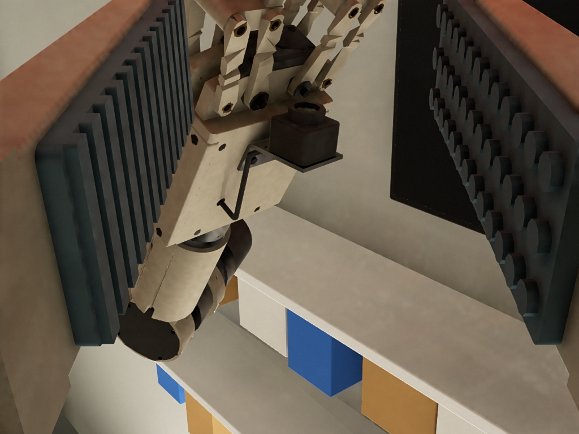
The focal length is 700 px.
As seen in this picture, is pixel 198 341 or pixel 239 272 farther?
pixel 198 341

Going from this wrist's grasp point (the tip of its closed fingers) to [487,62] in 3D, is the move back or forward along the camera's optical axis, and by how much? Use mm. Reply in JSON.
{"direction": "back", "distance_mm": 28}

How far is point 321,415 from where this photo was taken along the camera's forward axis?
3.966 feet

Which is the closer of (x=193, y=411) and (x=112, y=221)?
(x=112, y=221)

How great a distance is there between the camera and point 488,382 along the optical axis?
767 mm

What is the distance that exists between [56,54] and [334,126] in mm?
250

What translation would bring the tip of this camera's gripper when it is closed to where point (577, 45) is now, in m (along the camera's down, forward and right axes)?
(0.007, -0.033, 0.025)

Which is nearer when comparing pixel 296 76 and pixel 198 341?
pixel 296 76

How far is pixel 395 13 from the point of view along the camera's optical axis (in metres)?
0.915

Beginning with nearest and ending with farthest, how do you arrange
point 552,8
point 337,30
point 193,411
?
point 337,30, point 552,8, point 193,411

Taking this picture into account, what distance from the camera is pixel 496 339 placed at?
0.844 m

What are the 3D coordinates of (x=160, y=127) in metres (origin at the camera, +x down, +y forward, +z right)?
(-0.010, 0.082, -0.015)

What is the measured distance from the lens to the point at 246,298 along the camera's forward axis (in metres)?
1.140

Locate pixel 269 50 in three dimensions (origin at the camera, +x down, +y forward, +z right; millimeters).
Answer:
(-70, 291, -8)

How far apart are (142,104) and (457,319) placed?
861mm

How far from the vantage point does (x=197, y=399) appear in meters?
1.276

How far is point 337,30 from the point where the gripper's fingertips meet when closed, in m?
0.223

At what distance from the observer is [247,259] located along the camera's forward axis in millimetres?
1057

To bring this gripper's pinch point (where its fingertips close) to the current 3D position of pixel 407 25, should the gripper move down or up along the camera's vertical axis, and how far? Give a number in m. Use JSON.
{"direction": "up", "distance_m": 0.202}

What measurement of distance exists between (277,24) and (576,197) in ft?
0.794

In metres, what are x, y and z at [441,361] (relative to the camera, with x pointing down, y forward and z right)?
(0.167, 0.805, 0.176)

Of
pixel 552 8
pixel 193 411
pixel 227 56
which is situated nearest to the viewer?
pixel 227 56

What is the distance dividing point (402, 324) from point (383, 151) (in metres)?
0.259

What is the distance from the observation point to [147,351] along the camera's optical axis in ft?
1.580

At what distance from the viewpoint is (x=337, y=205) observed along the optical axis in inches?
43.88

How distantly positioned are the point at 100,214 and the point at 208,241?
332mm

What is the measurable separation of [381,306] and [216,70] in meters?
0.656
